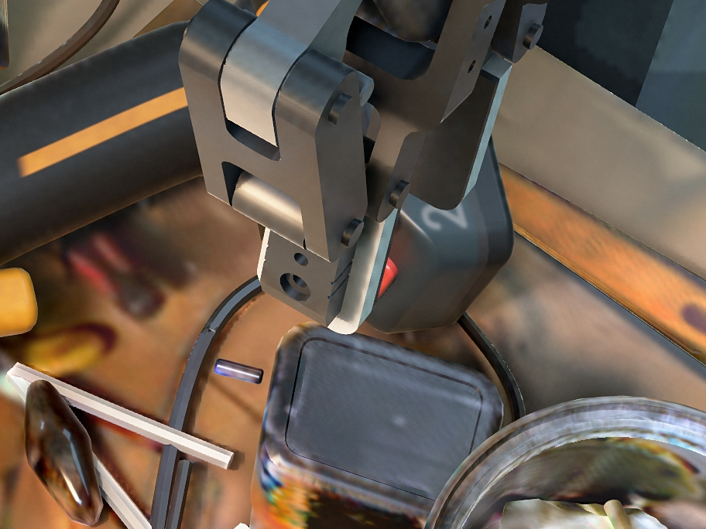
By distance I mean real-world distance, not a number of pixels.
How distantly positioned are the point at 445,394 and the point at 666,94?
32.8 cm

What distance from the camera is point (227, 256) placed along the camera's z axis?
0.72 meters

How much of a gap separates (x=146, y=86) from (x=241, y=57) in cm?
30.0

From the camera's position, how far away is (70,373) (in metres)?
0.69

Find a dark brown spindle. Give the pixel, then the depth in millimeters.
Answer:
(55,456), 663 millimeters

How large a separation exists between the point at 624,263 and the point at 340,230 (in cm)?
35.2

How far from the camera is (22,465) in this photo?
676 mm

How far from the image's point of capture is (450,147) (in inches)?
18.94

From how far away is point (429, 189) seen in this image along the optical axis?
1.611 feet

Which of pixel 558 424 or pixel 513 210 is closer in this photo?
pixel 558 424

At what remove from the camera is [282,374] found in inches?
24.63

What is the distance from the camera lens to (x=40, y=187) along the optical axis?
2.139ft

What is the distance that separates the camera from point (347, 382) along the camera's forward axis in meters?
0.63

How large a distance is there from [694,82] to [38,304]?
1.157 feet

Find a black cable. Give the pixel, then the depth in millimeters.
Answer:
[183,415], 683 millimeters

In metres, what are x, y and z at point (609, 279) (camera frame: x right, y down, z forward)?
(0.076, 0.004, 0.751)

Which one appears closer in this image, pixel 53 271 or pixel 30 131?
pixel 30 131

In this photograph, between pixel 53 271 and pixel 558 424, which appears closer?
pixel 558 424

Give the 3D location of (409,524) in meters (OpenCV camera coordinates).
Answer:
(0.014, 0.064, 0.620)
